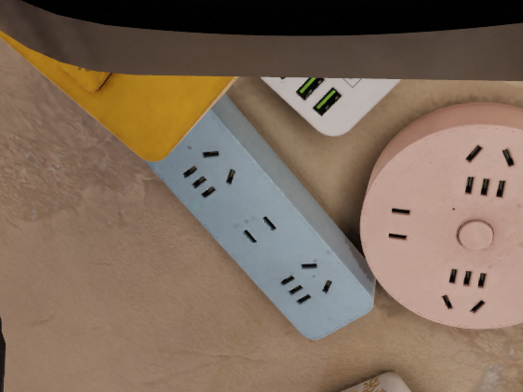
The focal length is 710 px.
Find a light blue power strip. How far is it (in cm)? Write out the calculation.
Pixel: (235, 178)
Opposite edges: (231, 256), (308, 191)
Apparent span = √((308 − 231)² + (256 − 191)²) = 101 px
True span ≈ 4.9 cm
Depth = focal length × true span / apparent span = 710 × 4.9 / 101 = 34.4 cm
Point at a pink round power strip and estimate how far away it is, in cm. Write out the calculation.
Pixel: (496, 236)
Opposite edges: (481, 102), (481, 328)
Apparent span = 328 − 102 = 226 px
True span ≈ 10.4 cm
Depth = focal length × true span / apparent span = 710 × 10.4 / 226 = 32.7 cm
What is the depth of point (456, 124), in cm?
29.0
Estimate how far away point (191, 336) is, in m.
0.413
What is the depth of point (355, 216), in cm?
35.1
